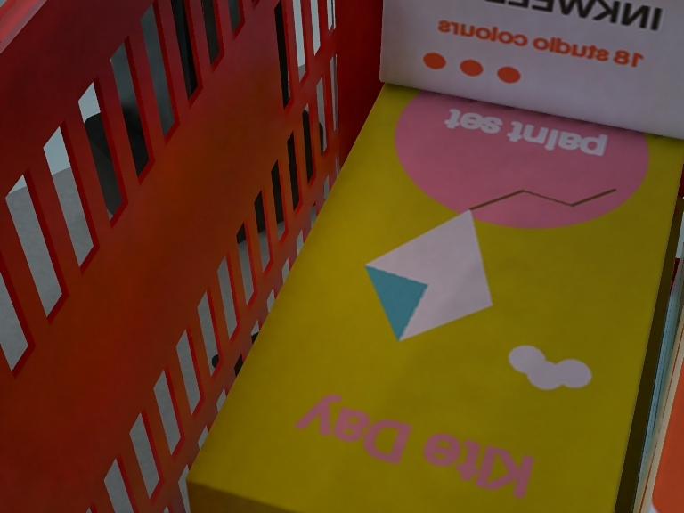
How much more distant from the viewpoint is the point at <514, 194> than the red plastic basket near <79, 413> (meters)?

0.099 meters

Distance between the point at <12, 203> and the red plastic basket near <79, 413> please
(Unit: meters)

0.774 meters

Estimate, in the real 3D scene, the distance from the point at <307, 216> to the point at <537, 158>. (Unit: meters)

0.094 meters

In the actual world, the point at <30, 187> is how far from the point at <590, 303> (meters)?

0.178 meters

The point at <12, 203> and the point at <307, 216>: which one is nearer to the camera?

the point at <307, 216>

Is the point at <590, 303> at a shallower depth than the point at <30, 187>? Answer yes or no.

no

